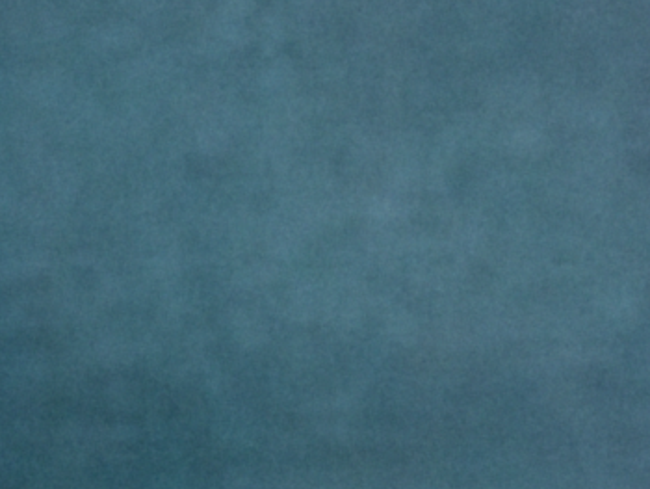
The photo places point column 64, row 285 at a depth of 40.7 cm.
The camera is separated from point column 403, row 201 by 40.6 cm.
From where the picture was taken, point column 461, row 225 is about 40.7 cm away.
The camera sees point column 62, row 352 at a depth of 41.0 cm.
The actual distance between point column 424, row 424 and point column 403, row 201 is close to 6.5 cm.
The estimated depth of point column 424, row 424 from the camera is 41.7 cm.
